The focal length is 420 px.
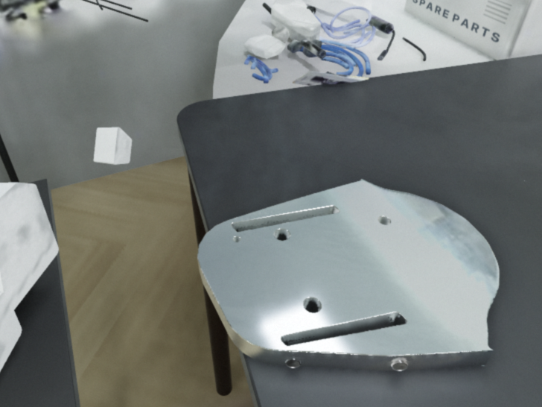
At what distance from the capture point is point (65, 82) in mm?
1370

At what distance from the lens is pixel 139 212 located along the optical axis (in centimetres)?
149.1

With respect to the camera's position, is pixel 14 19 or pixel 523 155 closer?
pixel 523 155

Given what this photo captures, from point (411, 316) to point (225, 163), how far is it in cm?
25.2

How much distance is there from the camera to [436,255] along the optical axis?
340mm

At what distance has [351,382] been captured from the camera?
28.0 cm

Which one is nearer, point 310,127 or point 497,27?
point 310,127

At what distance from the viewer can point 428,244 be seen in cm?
34.9

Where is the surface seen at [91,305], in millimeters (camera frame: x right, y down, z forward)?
(-515, 290, 1187)

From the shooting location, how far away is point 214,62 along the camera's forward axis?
157.4cm

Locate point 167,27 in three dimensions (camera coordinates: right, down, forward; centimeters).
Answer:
(-35.9, -60.5, 141.9)

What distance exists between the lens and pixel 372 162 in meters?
0.468

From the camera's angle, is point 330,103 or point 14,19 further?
point 14,19

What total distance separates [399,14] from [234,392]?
3.119 feet

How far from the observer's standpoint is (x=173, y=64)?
4.939 feet

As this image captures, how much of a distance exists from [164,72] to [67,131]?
0.410m

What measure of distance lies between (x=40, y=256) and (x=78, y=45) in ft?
3.931
